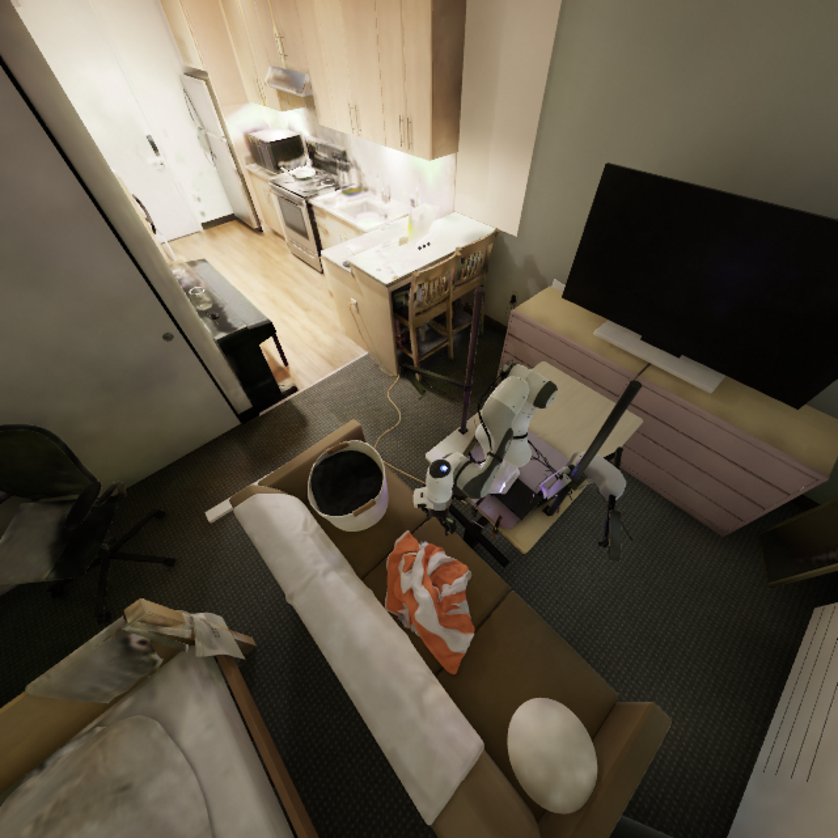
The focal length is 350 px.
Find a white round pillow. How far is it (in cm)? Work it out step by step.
Pixel: (561, 779)
Edges: (513, 768), (592, 742)
Size in pixels = sqrt((592 - 513)^2 + (768 - 742)^2) = 83 px
True size: about 29.1 cm
Depth = focal length * true size / size in pixels = 350 * 29.1 / 83 = 122.7 cm
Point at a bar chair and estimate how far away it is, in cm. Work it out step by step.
Pixel: (434, 301)
Edges: (400, 306), (451, 310)
Size in pixels = sqrt((451 - 400)^2 + (310 - 306)^2) = 51 px
True size: about 44.5 cm
Depth = focal length * true size / size in pixels = 350 * 44.5 / 51 = 305.4 cm
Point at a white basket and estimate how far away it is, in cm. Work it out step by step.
Pixel: (345, 523)
Edges: (341, 442), (352, 531)
Size in pixels = sqrt((352 - 341)^2 + (531 - 442)^2) = 90 px
True size: about 47.0 cm
Depth = focal length * true size / size in pixels = 350 * 47.0 / 90 = 182.8 cm
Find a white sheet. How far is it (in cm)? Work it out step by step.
Pixel: (407, 690)
Edges: (273, 493), (457, 786)
Size in pixels = sqrt((457 - 273)^2 + (786 - 493)^2) = 346 px
True size: about 128.6 cm
Depth = focal length * true size / size in pixels = 350 * 128.6 / 346 = 130.1 cm
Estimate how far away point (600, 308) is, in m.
2.37
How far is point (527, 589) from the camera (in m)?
2.15
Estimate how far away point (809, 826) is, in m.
1.15
